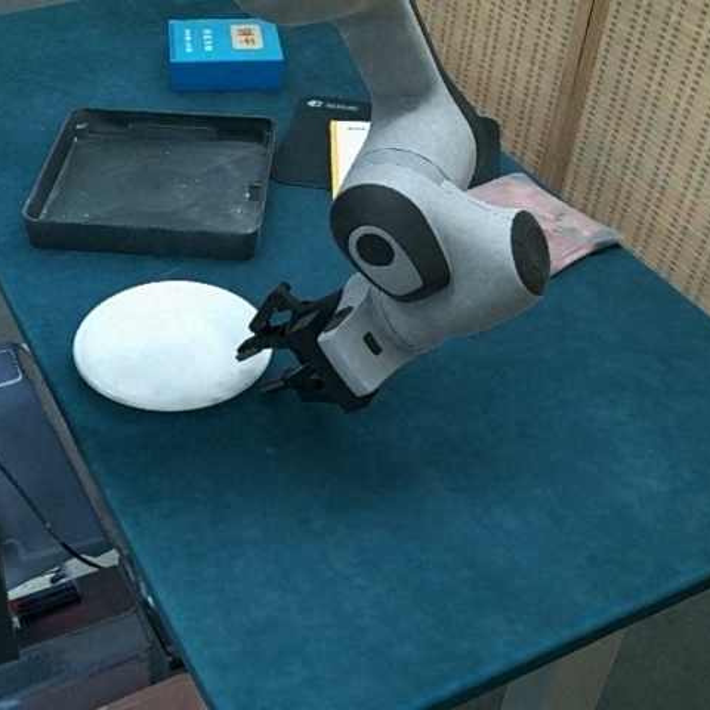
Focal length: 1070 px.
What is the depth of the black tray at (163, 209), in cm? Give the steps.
Real size ~ 28.4 cm
Opposite edges: (38, 176), (266, 189)
Size in the image = sqrt((266 - 38)**2 + (189 - 176)**2) = 228 px
Depth = focal length * real size / size in the image = 1070 * 28.4 / 228 = 133.3 cm
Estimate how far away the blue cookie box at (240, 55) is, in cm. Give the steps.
Real size ~ 16.4 cm
Opposite edges: (170, 55), (282, 55)
Size in the image = 282 - 170 = 112 px
Depth = focal length * real size / size in the image = 1070 * 16.4 / 112 = 156.7 cm
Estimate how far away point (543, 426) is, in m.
1.069
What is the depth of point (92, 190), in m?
1.369
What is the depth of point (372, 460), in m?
1.027
